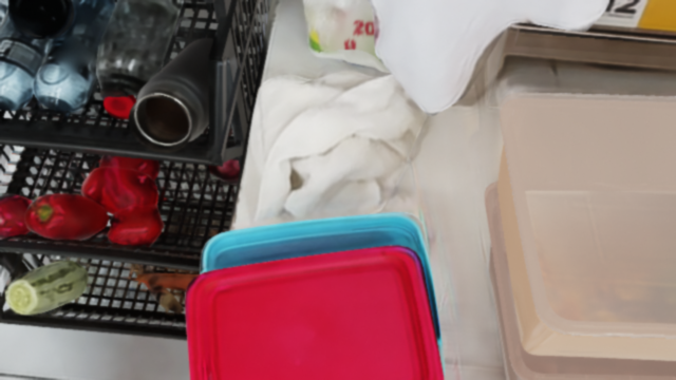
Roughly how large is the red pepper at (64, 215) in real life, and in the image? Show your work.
Real span ≈ 10.8 cm
Edges: (24, 214), (109, 218)
Apparent span = √((109 − 24)² + (218 − 214)²) = 85 px
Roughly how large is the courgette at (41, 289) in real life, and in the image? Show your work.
Real span ≈ 13.0 cm
Edges: (6, 301), (87, 274)
Apparent span = √((87 − 6)² + (301 − 274)²) = 85 px
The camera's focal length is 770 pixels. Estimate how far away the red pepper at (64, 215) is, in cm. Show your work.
Depth = focal length × real span / apparent span = 770 × 10.8 / 85 = 97.8 cm
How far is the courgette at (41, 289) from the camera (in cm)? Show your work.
Depth = focal length × real span / apparent span = 770 × 13.0 / 85 = 117.8 cm
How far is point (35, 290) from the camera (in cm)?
113.7
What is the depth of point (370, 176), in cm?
63.0
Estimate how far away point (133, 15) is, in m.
0.877
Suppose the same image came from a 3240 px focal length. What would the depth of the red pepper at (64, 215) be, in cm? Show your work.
Depth = focal length × real span / apparent span = 3240 × 10.8 / 85 = 411.7 cm
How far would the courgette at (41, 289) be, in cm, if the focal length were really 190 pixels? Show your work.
Depth = focal length × real span / apparent span = 190 × 13.0 / 85 = 29.1 cm
